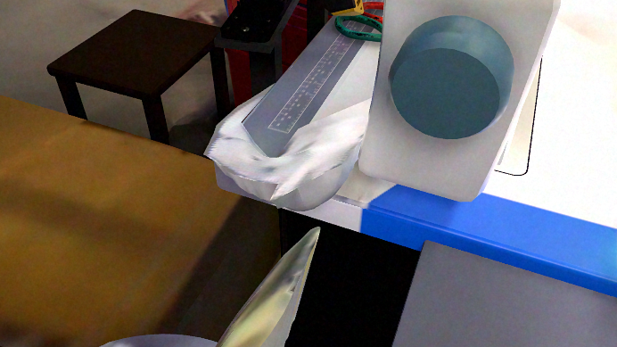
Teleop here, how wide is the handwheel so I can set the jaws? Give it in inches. Maybe 2.9 inches.
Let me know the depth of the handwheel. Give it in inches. Close to 12.5 inches.
